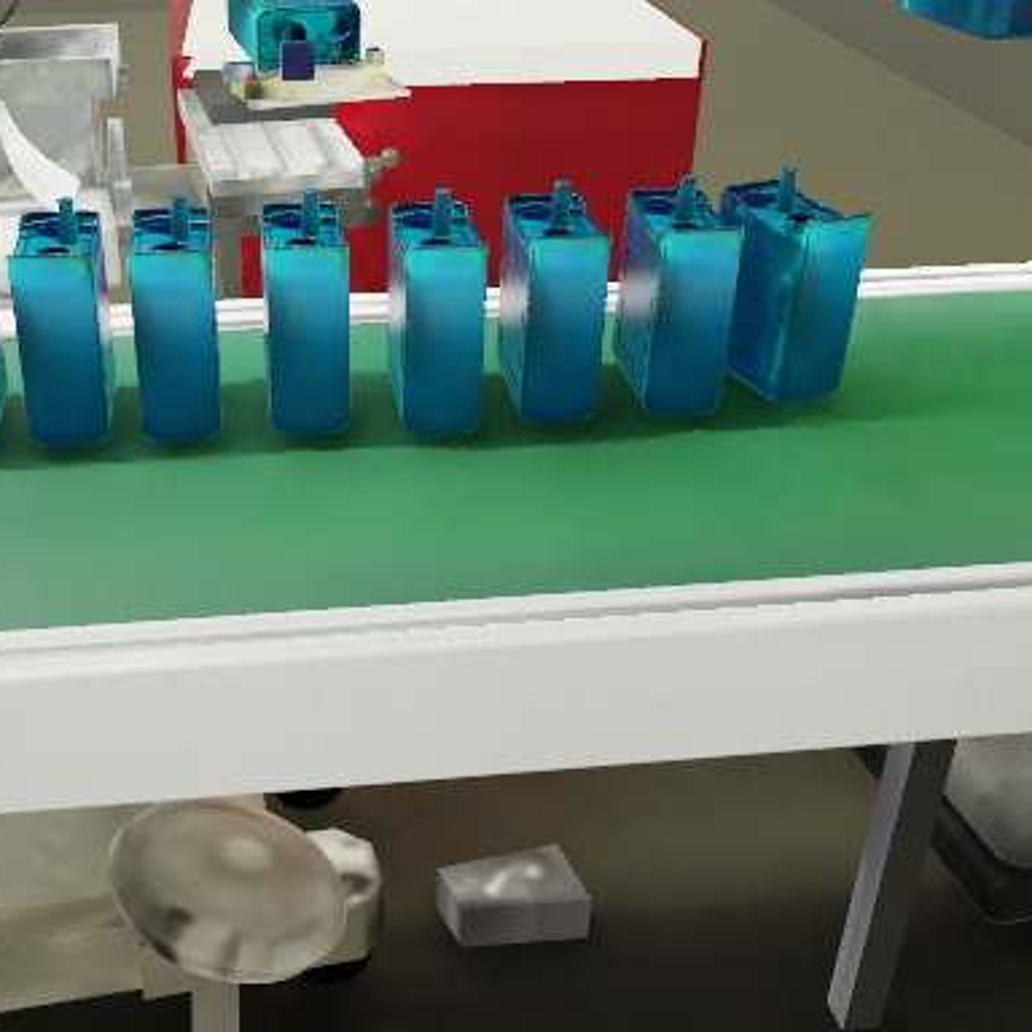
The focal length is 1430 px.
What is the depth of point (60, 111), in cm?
111.5
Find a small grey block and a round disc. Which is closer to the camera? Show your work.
Small grey block: at (477, 907), depth ≈ 156.9 cm
Round disc: at (278, 912), depth ≈ 120.3 cm
Comparison: 120.3 < 156.9
Answer: round disc
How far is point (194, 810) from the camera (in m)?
1.297
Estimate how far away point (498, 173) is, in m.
1.830
